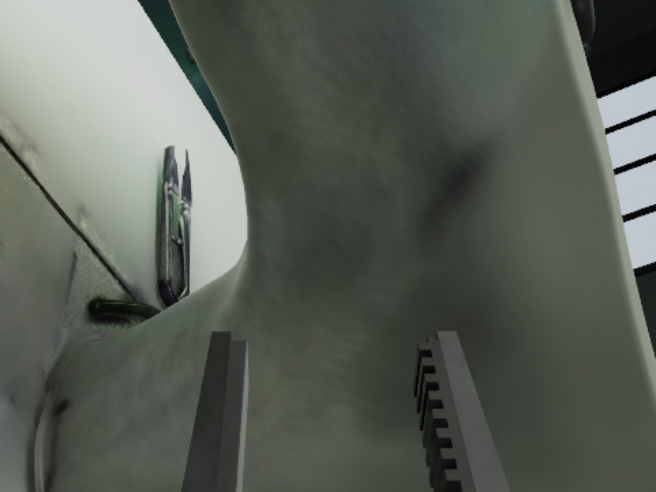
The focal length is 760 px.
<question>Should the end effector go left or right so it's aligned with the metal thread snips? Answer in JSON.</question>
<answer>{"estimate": "left"}</answer>
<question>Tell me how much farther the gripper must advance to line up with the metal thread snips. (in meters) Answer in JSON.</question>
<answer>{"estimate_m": 0.252}</answer>
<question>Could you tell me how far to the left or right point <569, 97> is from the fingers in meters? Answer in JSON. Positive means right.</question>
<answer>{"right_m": 0.055}</answer>
